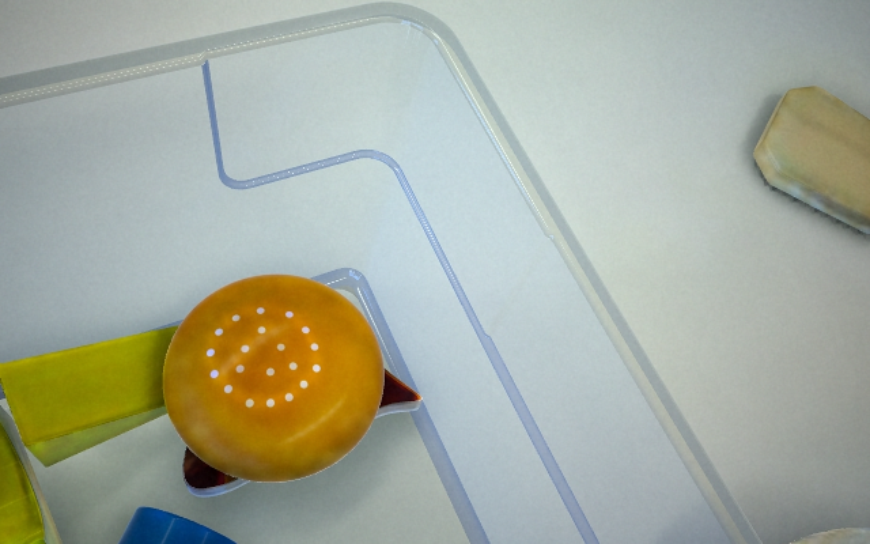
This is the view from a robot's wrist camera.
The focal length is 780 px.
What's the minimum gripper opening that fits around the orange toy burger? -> 7.1 centimetres
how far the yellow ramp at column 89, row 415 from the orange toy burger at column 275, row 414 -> 5.7 centimetres
